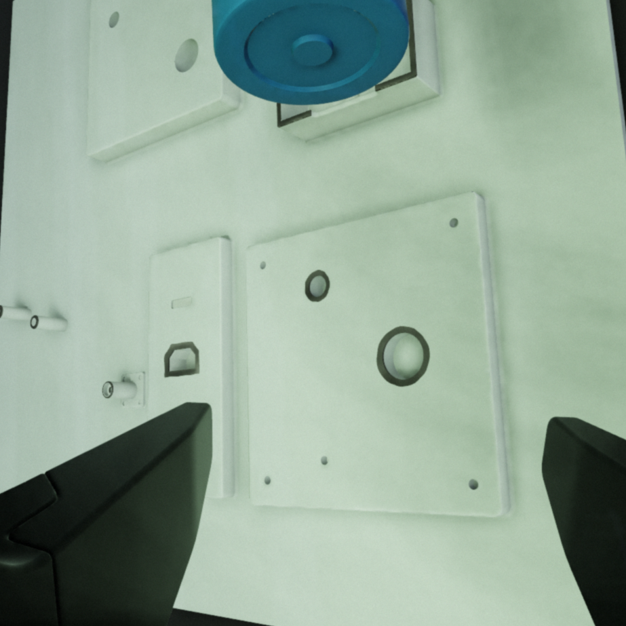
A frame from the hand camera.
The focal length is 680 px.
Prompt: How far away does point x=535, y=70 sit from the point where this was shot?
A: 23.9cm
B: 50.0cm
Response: A

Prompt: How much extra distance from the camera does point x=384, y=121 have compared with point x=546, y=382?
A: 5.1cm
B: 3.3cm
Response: A

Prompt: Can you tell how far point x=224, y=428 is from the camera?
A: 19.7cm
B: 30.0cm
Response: B

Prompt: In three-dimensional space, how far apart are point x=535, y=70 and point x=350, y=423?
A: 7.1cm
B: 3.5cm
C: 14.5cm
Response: C

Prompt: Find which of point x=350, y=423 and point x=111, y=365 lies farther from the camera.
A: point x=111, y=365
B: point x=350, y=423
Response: A

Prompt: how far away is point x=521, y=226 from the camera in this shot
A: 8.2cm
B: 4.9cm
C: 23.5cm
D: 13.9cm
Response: C

